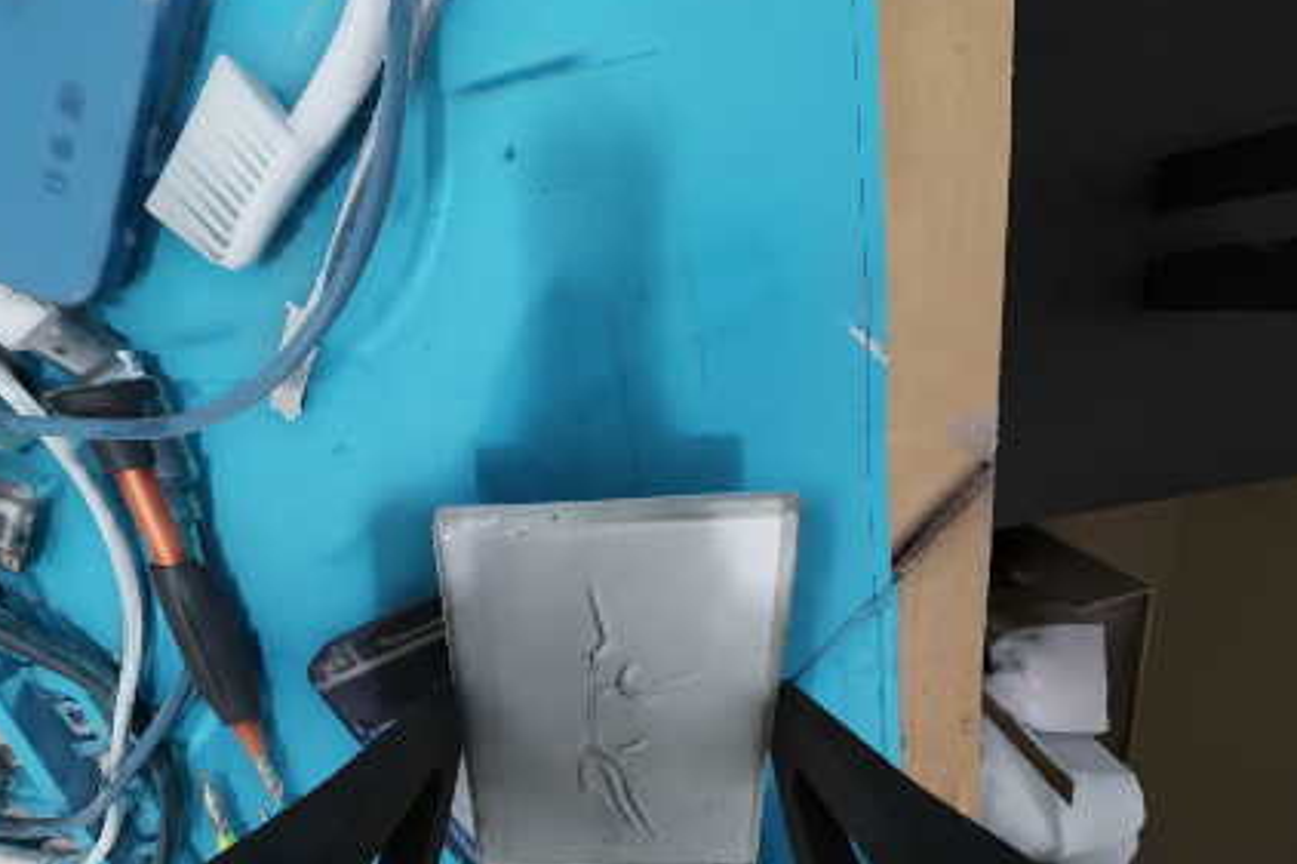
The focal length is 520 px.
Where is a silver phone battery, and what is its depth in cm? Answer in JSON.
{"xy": [668, 662], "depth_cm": 9.5}
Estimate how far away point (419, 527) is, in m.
0.13
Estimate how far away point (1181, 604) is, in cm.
94.6
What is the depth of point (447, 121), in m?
0.10
